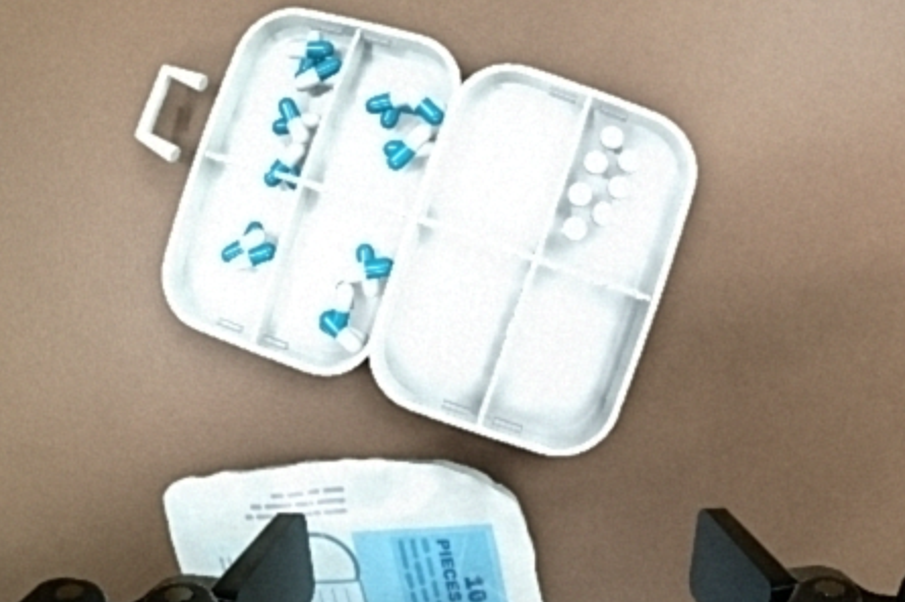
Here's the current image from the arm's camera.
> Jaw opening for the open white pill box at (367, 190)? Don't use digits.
one hundred three millimetres
